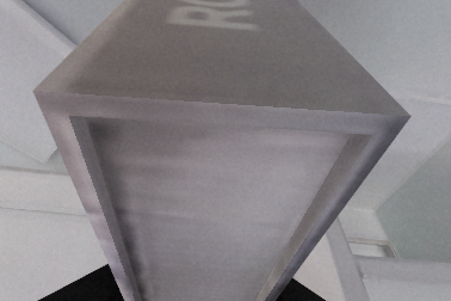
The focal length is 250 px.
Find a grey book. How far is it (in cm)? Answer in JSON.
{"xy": [180, 127], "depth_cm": 3.2}
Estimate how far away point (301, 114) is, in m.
0.027
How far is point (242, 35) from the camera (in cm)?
4.1
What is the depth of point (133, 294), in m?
0.064
